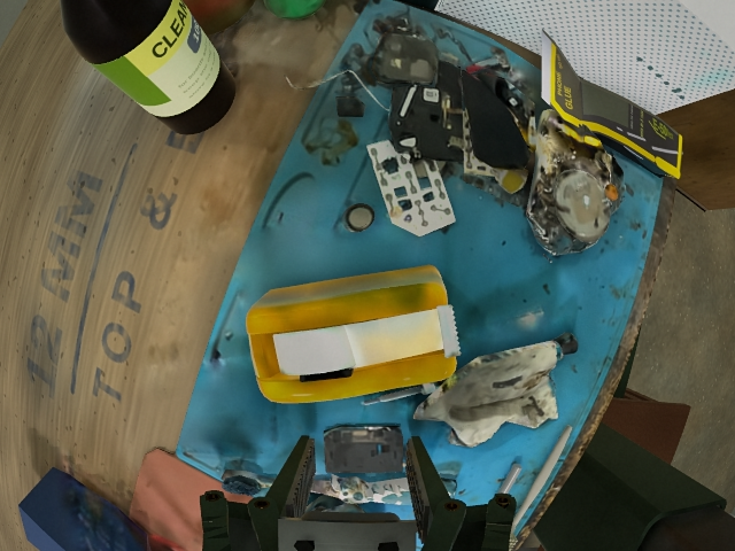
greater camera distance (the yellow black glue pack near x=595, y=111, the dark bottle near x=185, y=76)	the yellow black glue pack
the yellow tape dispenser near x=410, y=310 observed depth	16.9 cm
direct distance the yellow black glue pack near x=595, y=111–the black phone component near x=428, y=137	11.4 cm
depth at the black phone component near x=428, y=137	20.4 cm
